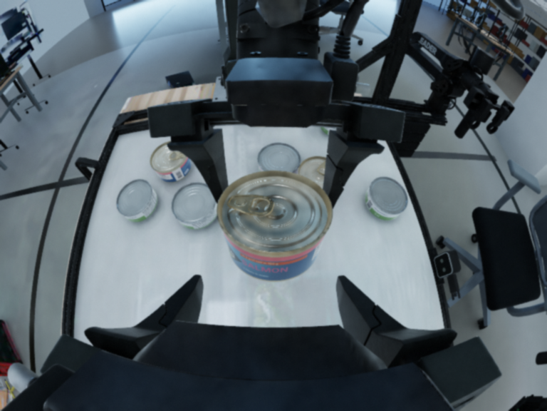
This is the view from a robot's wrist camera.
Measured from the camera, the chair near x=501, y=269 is twenty-six inches away.
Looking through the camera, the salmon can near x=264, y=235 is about six inches away.
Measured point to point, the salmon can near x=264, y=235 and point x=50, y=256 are seventy-five inches apart.
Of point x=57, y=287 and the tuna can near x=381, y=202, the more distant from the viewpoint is point x=57, y=287.
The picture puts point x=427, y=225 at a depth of fifty-one inches.
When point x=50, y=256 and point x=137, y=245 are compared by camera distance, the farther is point x=50, y=256.
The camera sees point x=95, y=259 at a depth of fifteen inches.
